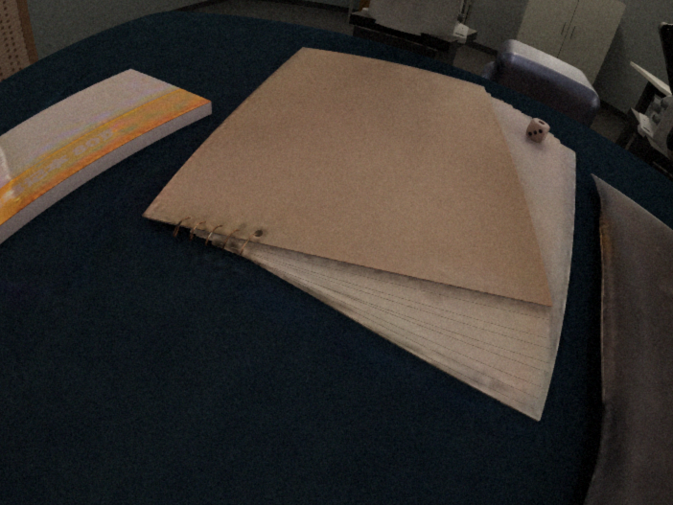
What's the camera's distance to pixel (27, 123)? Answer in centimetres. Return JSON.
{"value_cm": 21.4}
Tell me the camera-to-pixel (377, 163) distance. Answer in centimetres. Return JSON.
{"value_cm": 21.2}
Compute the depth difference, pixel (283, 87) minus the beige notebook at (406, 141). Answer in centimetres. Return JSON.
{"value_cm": 3.8}
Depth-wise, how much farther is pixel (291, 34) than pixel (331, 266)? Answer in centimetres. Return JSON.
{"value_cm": 24.9}
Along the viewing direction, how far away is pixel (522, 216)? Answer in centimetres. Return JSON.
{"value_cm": 19.7}
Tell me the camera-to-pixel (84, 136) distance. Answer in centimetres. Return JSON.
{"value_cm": 20.1}
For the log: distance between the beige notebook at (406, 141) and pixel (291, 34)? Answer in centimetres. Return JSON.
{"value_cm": 29.6}
